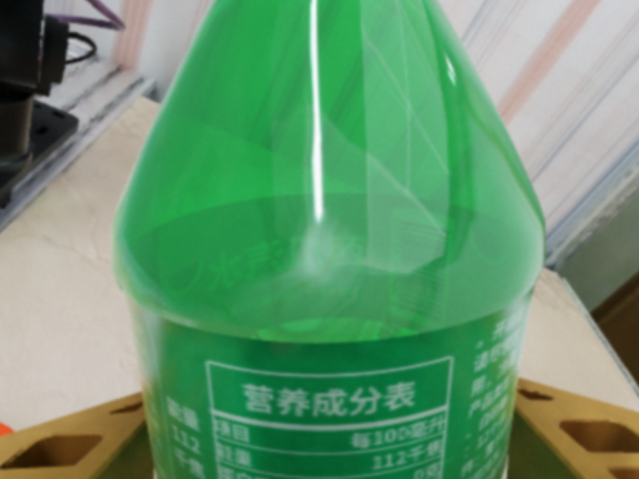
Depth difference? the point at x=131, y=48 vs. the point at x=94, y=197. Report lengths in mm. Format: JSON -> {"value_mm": 212}
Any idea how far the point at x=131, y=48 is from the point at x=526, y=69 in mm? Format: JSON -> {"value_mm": 553}
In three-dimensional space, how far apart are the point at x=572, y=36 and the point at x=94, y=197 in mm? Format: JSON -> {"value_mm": 628}
